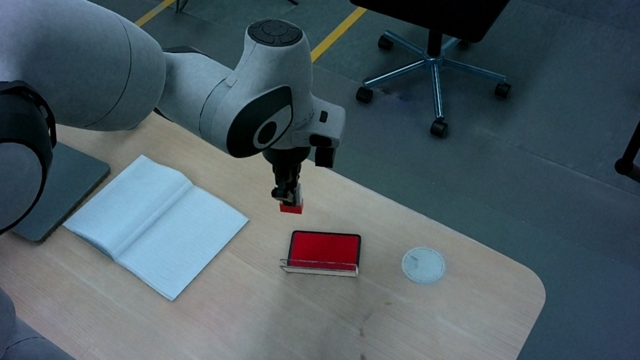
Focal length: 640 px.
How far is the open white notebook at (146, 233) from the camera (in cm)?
123.4
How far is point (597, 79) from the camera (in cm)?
241.1
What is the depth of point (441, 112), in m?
2.21
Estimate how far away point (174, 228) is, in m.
1.21
